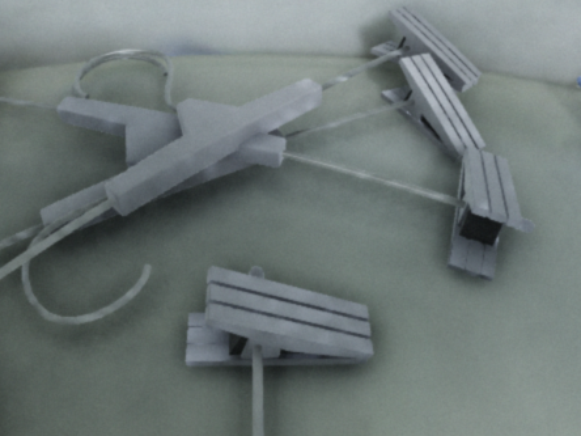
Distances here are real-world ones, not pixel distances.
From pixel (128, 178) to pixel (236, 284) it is 2 inches.
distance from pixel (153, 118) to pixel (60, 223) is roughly 2 inches
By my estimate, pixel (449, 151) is 9 inches from the camera.
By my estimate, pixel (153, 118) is 8 inches from the camera.
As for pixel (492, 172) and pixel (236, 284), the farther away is pixel (492, 172).
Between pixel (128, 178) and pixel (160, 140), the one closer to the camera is pixel (128, 178).
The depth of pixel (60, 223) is 7 inches.
